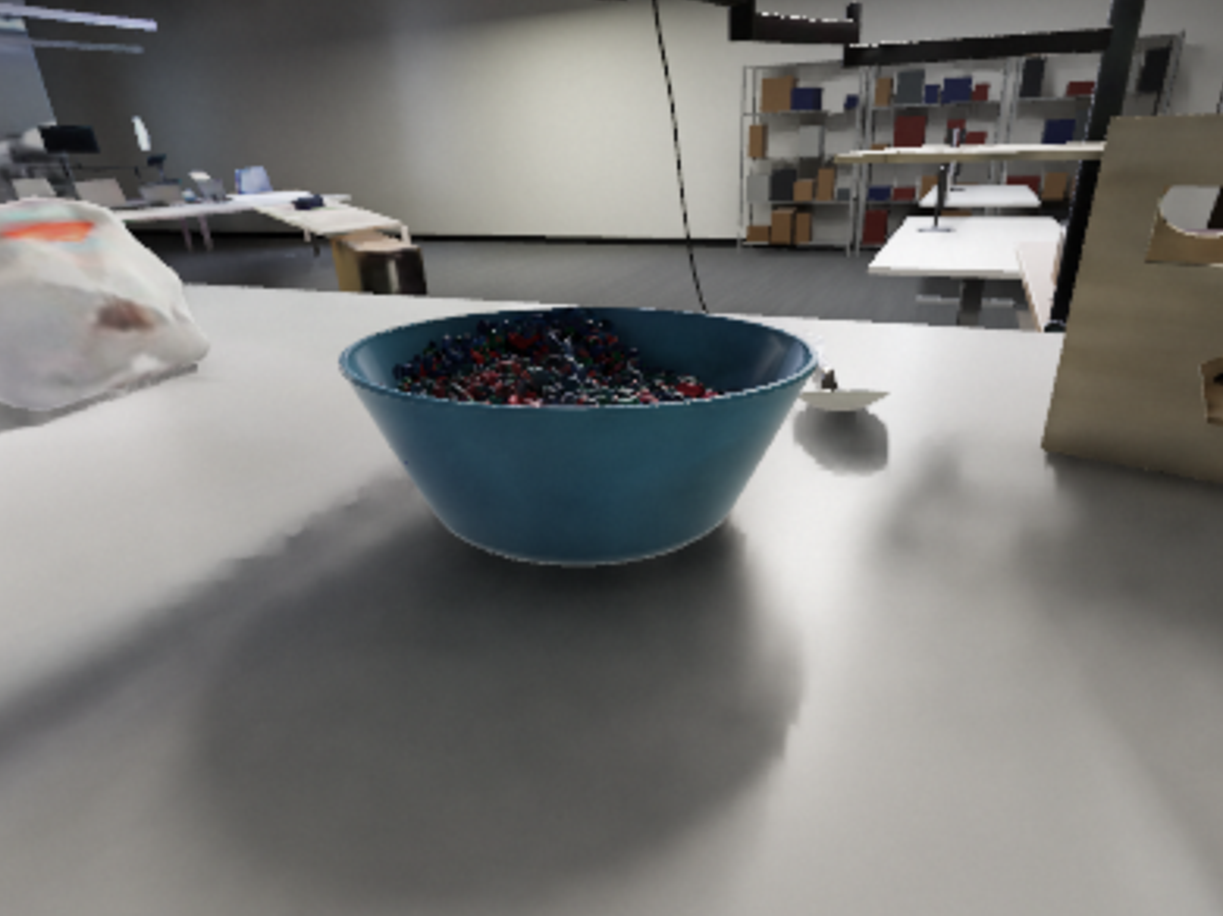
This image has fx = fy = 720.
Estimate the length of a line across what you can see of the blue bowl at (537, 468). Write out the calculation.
True size ≈ 12.7 cm
Edges: (382, 436), (774, 436)
Apparent size = 774 - 382 = 392 px
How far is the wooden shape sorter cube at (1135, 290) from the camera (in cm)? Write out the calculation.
True size ≈ 14.3 cm
Edges: (1135, 116), (1135, 466)
Apparent size = 466 - 116 = 350 px
Depth = focal length * true size / apparent size = 720 * 14.3 / 350 = 29.4 cm
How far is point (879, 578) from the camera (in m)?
0.248
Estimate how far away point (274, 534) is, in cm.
29.3
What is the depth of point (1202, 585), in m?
0.238
